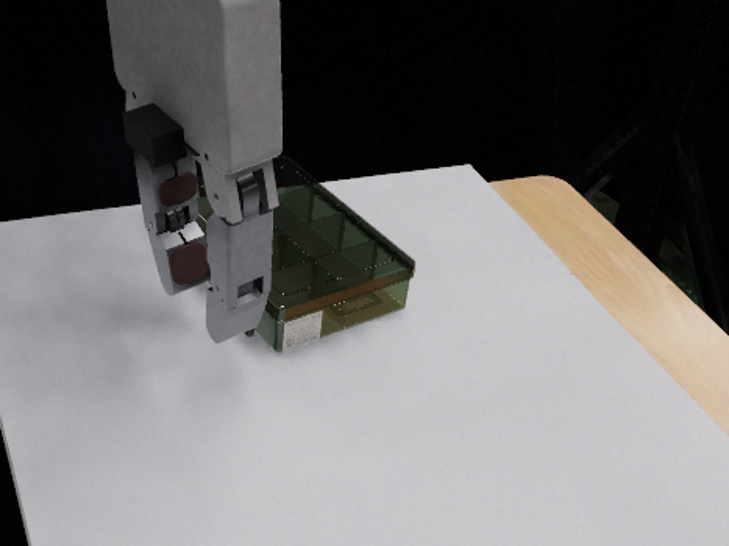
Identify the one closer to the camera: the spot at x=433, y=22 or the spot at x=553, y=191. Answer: Of the spot at x=433, y=22 and the spot at x=553, y=191, nearest the camera position is the spot at x=553, y=191.
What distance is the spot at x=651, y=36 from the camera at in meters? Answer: Measured from the camera, the spot at x=651, y=36 is 2.24 metres away.
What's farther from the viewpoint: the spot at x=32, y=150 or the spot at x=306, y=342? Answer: Ranking the spot at x=32, y=150 and the spot at x=306, y=342 by depth, the farther comes out as the spot at x=32, y=150.
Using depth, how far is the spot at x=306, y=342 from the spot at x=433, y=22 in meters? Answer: The distance from the spot at x=306, y=342 to the spot at x=433, y=22 is 1.25 metres.
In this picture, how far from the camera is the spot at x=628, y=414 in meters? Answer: Seen from the camera, the spot at x=628, y=414 lies at a depth of 0.88 metres.
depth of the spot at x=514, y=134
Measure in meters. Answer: The distance from the camera to the spot at x=514, y=134 comes out to 2.22 metres.
